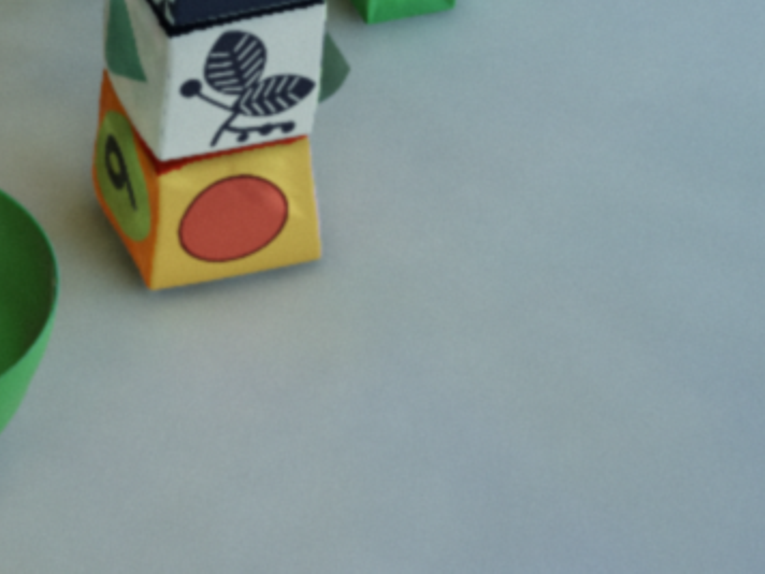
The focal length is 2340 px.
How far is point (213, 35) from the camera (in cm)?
100.5
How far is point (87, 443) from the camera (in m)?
1.040
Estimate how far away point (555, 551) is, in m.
1.018
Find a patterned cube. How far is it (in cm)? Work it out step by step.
Location: (291, 52)
Edge pixels: (103, 41), (324, 100)
Size in the image = √((324 − 103)² + (100 − 41)²) = 229 px
Physical size ≈ 10.4 cm
Depth = focal length × physical size / size in the image = 2340 × 10.4 / 229 = 106.3 cm
